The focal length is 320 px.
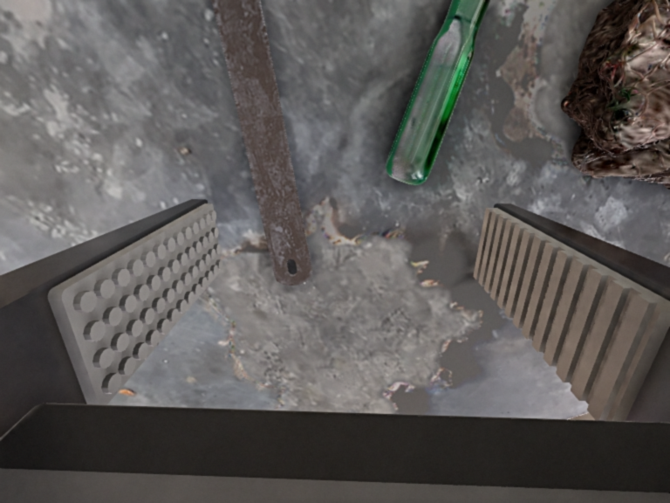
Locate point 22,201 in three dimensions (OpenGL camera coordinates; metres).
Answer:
(-0.192, 0.031, -0.195)

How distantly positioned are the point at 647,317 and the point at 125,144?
0.229m

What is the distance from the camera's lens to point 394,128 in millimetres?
182

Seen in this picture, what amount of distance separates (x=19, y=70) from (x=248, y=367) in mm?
221

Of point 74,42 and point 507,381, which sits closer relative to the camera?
point 74,42

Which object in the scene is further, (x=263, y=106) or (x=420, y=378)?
(x=420, y=378)

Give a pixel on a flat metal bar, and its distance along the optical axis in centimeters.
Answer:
[245, 77], 17.2 centimeters

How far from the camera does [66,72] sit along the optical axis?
6.84 inches

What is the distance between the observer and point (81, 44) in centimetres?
17.0

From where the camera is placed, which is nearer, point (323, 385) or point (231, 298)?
point (231, 298)

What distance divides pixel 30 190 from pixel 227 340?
0.151 metres

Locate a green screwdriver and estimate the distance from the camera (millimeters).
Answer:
[422,144], 160 millimeters

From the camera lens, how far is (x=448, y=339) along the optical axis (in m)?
0.225

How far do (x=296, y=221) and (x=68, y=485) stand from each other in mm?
178

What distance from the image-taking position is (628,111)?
0.147m

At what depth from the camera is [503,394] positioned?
239 millimetres

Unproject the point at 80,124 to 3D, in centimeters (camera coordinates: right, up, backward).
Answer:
(-14.6, 7.3, -18.2)

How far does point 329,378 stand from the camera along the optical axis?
0.235 m

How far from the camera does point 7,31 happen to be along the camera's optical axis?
16.8 centimetres
